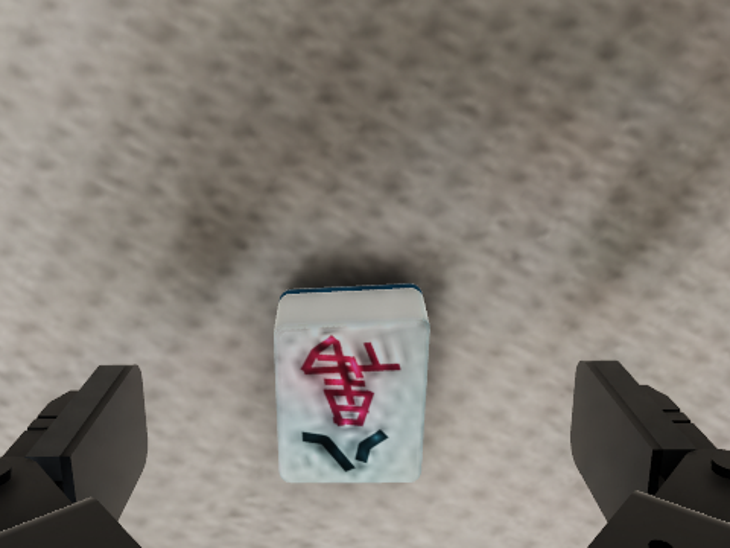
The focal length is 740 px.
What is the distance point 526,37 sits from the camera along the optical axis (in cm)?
15.4

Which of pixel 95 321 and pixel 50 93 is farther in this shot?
pixel 95 321

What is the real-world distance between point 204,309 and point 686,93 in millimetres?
120

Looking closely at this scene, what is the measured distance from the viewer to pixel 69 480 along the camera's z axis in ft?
0.356

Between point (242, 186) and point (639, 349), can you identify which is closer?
point (242, 186)

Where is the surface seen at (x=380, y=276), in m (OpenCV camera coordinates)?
(0.004, 0.001, 0.177)

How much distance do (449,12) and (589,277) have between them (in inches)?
2.79

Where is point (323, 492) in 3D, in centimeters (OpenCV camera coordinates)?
(-1.2, 6.0, 20.4)

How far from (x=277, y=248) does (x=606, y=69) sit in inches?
3.24

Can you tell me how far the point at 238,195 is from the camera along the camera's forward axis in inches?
6.59

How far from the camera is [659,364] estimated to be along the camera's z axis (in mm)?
189

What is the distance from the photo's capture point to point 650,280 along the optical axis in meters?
0.179

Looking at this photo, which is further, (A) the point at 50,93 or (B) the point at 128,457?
(A) the point at 50,93

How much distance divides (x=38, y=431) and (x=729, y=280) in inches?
6.12

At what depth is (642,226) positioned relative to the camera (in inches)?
6.82

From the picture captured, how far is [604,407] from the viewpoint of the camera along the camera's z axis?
5.10 inches

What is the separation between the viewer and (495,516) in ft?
0.685

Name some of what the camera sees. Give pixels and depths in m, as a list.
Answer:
- mahjong tile [350, 369]: 0.162 m
